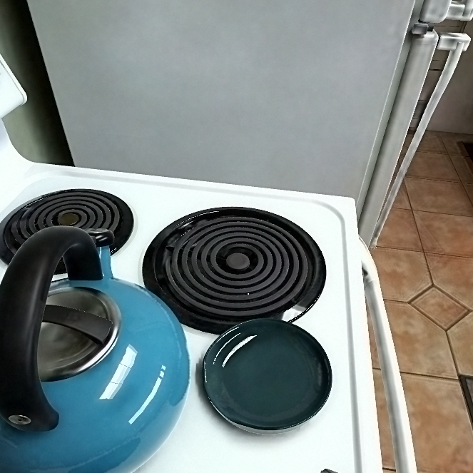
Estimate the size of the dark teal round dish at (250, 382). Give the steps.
Real size ≈ 12.7 cm
Edge pixels: (224, 332), (310, 419)
Apparent size = sqrt((310 - 224)^2 + (419 - 332)^2) = 122 px
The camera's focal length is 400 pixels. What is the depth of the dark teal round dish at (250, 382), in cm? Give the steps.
Distance = focal length * real size / apparent size = 400 * 12.7 / 122 = 41.6 cm
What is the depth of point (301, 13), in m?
0.670
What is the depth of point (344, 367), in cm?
42.9
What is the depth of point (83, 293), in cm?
34.5
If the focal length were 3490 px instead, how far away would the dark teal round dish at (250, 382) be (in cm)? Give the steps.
Distance = focal length * real size / apparent size = 3490 * 12.7 / 122 = 363.3 cm
